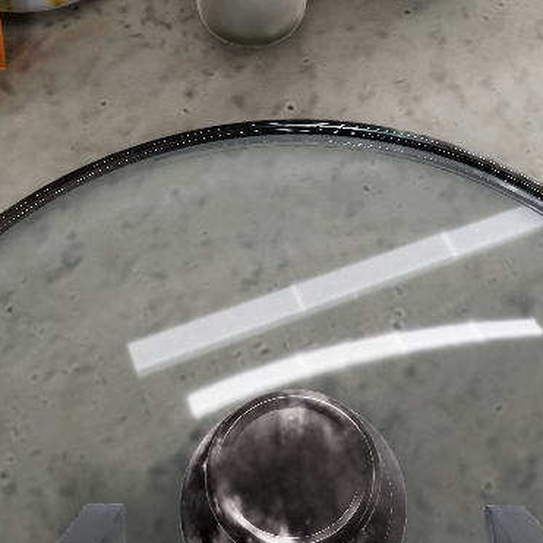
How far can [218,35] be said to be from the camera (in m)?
0.307

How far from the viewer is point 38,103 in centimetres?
29.9

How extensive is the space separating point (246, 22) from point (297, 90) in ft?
0.097

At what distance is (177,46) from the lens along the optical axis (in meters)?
0.312

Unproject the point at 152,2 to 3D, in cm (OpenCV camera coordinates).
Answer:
(-4.6, -10.4, 32.3)

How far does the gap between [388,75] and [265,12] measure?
5.0 centimetres

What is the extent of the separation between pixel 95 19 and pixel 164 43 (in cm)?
3.0

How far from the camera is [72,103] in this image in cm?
29.9

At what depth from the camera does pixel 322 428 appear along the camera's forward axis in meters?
0.186

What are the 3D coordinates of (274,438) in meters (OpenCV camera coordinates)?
(0.001, 0.037, 0.185)

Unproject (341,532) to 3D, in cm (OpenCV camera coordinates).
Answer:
(1.5, 5.4, 17.4)

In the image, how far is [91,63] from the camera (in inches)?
12.13

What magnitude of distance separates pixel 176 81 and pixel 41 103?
0.159 feet

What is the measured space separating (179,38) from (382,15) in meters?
0.078

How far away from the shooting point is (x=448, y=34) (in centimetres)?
31.2

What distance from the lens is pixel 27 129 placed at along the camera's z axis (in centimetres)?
29.4

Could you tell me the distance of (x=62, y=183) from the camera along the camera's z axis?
277 millimetres
